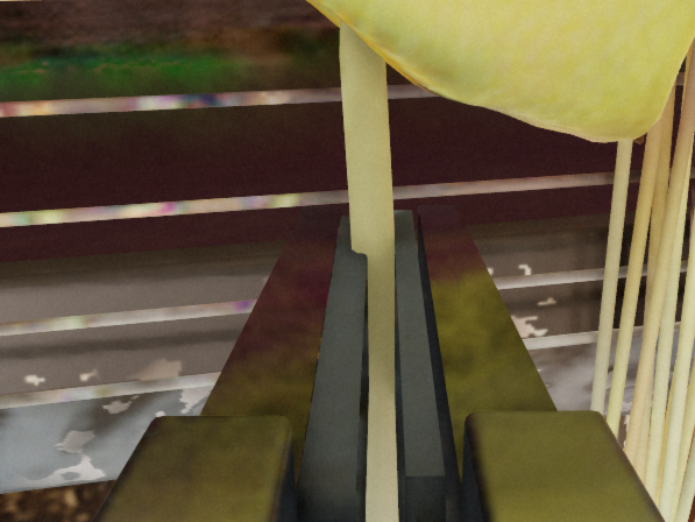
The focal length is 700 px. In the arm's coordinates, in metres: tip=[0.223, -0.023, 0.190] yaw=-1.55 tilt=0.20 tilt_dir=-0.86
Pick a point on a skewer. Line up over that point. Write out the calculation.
Skewer: pixel (665, 486)
Spot straight below the gripper: (296, 110)
Error right in the picture ≈ 0.076 m
Error up in the picture ≈ -0.076 m
Picture right, in the arm's axes = (cos(yaw), sin(yaw)) = (cos(-1.55), sin(-1.55)) = (0.021, -1.000)
Picture up, in the arm's axes = (-sin(yaw), cos(yaw)) = (1.000, 0.021)
Move = error right · picture right + error up · picture up = 0.076 · (0.021, -1.000) + (-0.076) · (1.000, 0.021) = (-0.074, -0.078) m
Target = tip + move = (0.223, -0.023) + (-0.074, -0.078) = (0.149, -0.101) m
Length of the move = √((-0.074)² + (-0.078)²) = 0.108 m
Lined up already (within 0.02 m)? 0.108 ≥ 0.02, so no
